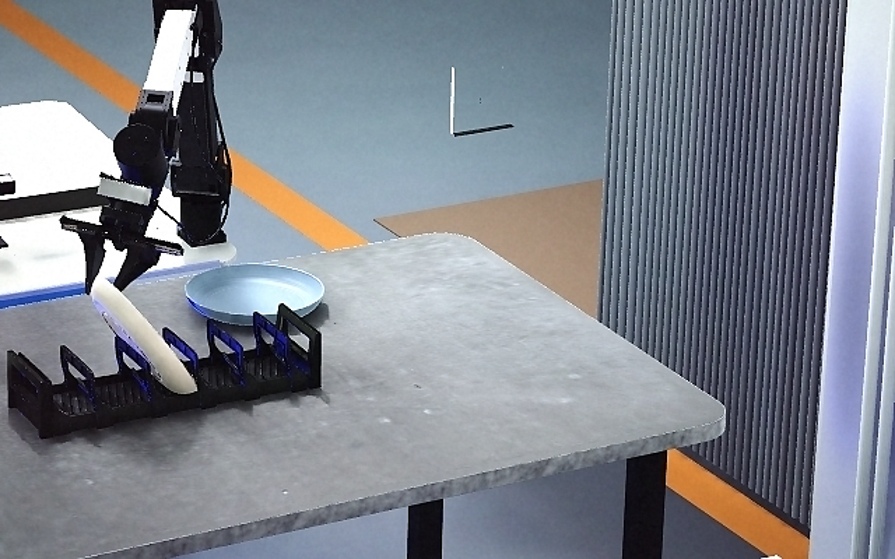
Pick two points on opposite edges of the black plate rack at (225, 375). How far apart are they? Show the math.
Physical size ≈ 41.5 cm
Edges: (8, 398), (321, 343)
Size in pixels = √((321 - 8)² + (398 - 343)²) = 318 px
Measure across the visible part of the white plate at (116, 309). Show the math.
Physical size ≈ 18.7 cm
Edges: (92, 284), (190, 392)
Size in pixels = √((190 - 92)² + (392 - 284)²) = 146 px
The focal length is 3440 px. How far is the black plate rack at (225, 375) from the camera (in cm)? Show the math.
Depth = focal length × physical size / size in pixels = 3440 × 41.5 / 318 = 448.9 cm
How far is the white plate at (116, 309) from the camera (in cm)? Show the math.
Depth = focal length × physical size / size in pixels = 3440 × 18.7 / 146 = 440.6 cm
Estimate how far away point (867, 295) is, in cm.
537.9
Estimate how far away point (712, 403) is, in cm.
453.5
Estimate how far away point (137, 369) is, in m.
4.59
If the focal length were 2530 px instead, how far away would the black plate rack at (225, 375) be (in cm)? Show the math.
Depth = focal length × physical size / size in pixels = 2530 × 41.5 / 318 = 330.2 cm
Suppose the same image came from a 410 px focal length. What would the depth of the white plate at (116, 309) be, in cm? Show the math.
Depth = focal length × physical size / size in pixels = 410 × 18.7 / 146 = 52.5 cm
